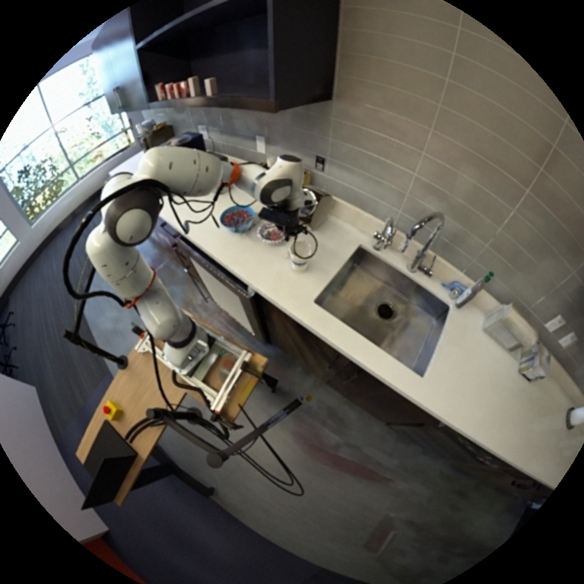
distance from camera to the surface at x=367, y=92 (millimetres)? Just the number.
570
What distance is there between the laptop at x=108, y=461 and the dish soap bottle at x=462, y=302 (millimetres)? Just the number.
1579
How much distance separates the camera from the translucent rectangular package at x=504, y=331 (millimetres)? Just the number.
705
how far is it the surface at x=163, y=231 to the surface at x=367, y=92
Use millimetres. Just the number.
1558
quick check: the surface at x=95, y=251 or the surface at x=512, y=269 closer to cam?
surface at x=95, y=251
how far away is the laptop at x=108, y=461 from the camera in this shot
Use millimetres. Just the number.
456
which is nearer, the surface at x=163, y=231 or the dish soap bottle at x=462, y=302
dish soap bottle at x=462, y=302
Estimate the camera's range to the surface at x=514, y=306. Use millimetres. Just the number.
653
